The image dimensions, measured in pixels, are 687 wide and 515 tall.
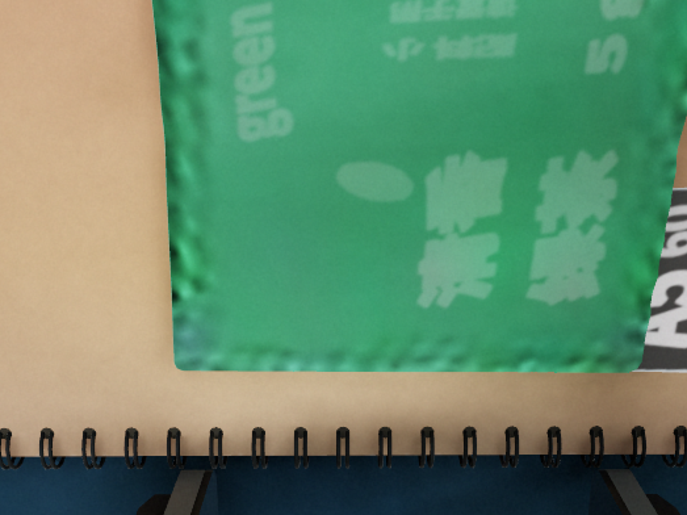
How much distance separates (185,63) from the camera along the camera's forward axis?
0.465 feet

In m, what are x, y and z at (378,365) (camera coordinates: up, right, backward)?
(-0.021, 0.007, -0.166)

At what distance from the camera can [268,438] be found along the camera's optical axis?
0.575 feet

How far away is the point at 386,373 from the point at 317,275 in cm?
2.7

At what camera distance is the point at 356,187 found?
0.148 m

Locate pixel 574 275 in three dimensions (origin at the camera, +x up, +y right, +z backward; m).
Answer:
(-0.003, 0.043, -0.157)

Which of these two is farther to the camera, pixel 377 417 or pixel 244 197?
pixel 377 417

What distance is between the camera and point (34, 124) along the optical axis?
150 millimetres

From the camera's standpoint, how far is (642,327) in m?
0.162

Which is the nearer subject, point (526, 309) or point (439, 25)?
point (439, 25)

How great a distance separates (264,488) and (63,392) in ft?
0.161

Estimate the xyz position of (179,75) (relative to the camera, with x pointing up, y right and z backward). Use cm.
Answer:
(3.0, -2.7, -14.3)

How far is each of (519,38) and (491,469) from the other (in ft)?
0.314

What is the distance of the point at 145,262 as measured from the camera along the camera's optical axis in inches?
6.29

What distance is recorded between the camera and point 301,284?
158 mm

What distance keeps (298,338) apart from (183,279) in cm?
2.4

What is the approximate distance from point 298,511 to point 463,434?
4.4 cm

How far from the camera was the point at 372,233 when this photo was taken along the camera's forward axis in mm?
153

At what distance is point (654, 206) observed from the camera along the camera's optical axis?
5.99 inches

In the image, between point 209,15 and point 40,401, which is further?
point 40,401
